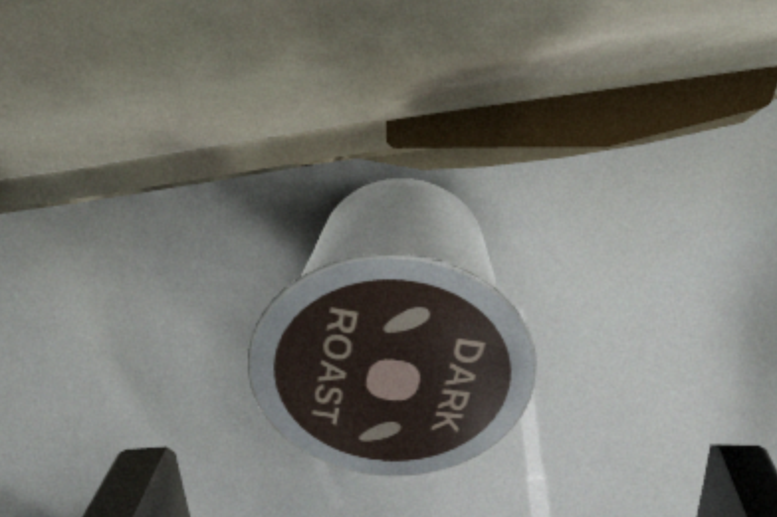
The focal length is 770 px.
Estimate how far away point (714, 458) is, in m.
0.10
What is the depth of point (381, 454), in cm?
15.0
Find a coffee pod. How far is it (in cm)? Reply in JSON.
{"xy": [443, 389], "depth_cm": 14.0}
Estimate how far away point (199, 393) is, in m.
0.20
